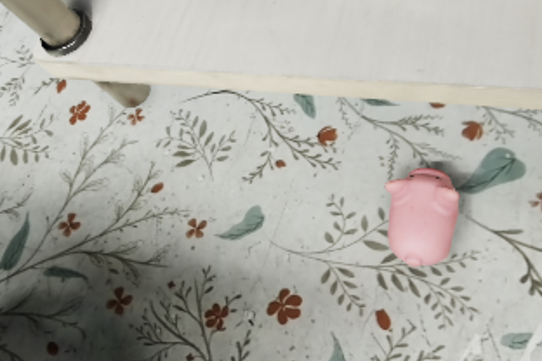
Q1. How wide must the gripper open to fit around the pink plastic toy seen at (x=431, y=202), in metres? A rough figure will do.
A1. around 0.03 m

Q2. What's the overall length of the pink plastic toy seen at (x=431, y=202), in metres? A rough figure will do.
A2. around 0.05 m

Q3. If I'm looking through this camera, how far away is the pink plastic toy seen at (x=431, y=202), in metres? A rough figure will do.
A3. around 0.23 m

